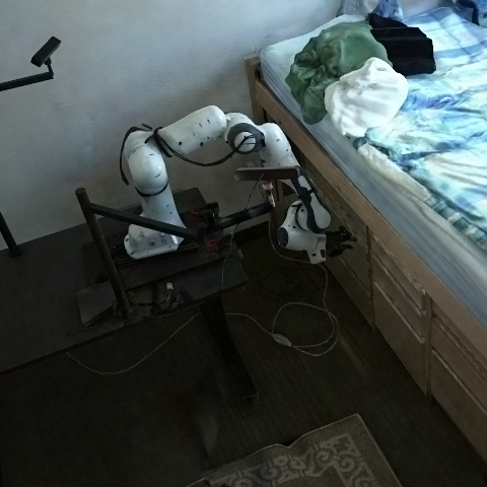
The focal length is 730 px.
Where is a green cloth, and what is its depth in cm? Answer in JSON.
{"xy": [339, 45], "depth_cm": 265.6}
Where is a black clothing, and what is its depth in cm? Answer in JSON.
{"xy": [398, 46], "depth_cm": 269.5}
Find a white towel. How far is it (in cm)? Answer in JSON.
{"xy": [361, 109], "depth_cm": 247.4}
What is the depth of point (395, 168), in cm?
228.3
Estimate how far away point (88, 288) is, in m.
2.490
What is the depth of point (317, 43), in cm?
271.1
